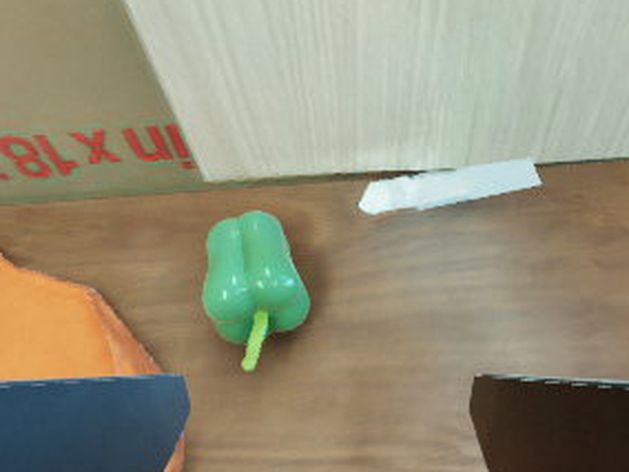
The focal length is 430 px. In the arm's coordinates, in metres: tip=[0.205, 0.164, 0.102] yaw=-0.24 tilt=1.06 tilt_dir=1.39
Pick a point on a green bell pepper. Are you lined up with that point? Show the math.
Green bell pepper: pixel (251, 309)
Where the gripper would land if it went straight down: (359, 448)
Offset right in the picture ≈ -0.044 m
Offset up in the picture ≈ 0.052 m
Picture right, in the arm's axes = (cos(yaw), sin(yaw)) = (cos(-0.24), sin(-0.24)) = (0.971, -0.238)
Picture up, in the arm's axes = (-sin(yaw), cos(yaw)) = (0.238, 0.971)
Move = offset right · picture right + offset up · picture up = -0.044 · (0.971, -0.238) + 0.052 · (0.238, 0.971) = (-0.030, 0.061) m
New position = tip + move = (0.205, 0.164) + (-0.030, 0.061) = (0.175, 0.225) m
Length of the move = √((-0.030)² + 0.061²) = 0.068 m
Lined up (within 0.02 m)? 0.068 ≥ 0.02, so no
